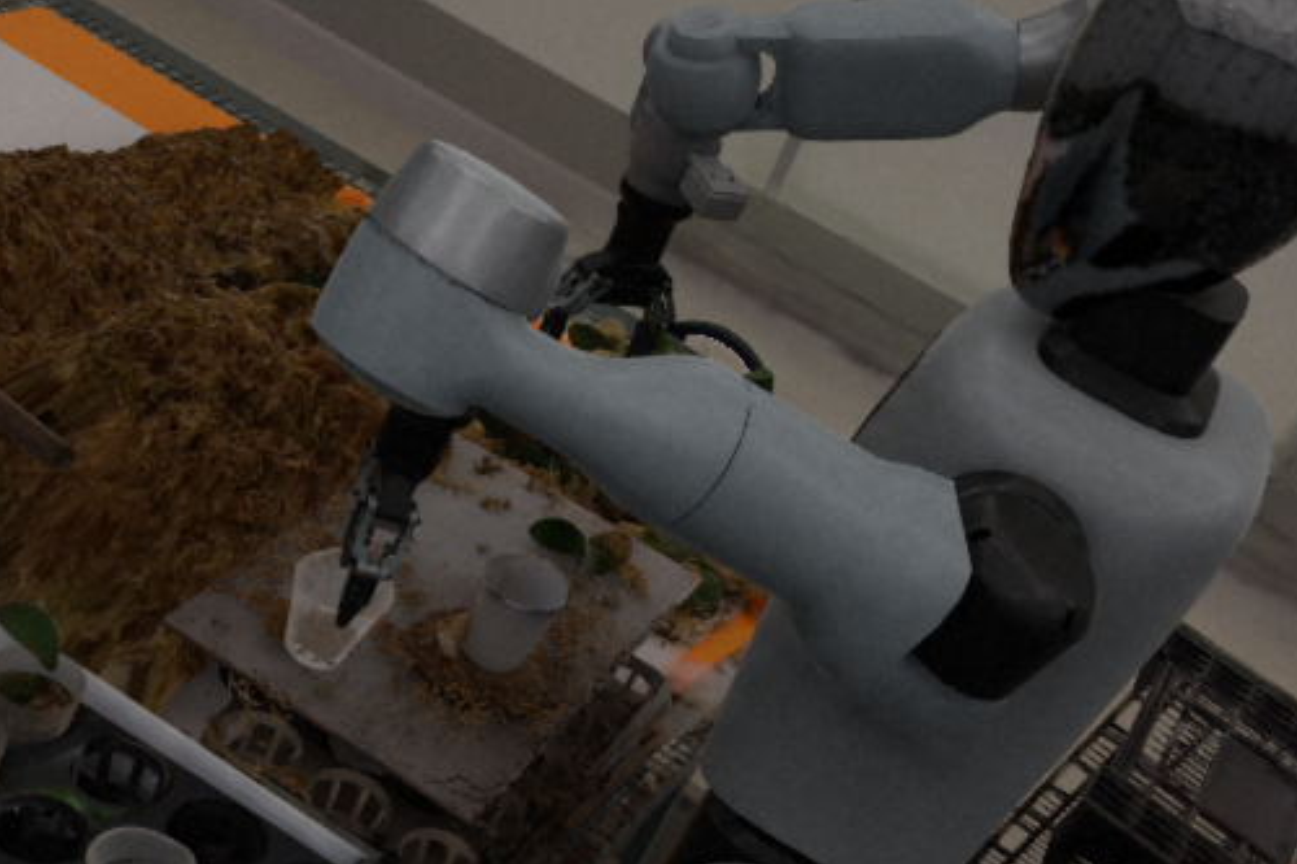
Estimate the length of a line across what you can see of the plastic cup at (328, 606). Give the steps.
Actual span ~ 7.0 cm
Opposite edges: (293, 576), (362, 636)
Span in pixels = sqrt((362 - 293)**2 + (636 - 576)**2) = 91 px
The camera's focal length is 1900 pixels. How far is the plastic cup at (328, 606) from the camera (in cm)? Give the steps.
Distance = focal length * actual span / span in pixels = 1900 * 7.0 / 91 = 146.2 cm
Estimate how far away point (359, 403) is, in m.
1.868
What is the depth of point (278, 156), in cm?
240.8
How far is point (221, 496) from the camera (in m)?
1.611
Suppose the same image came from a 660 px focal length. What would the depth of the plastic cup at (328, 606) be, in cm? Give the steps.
Distance = focal length * actual span / span in pixels = 660 * 7.0 / 91 = 50.8 cm
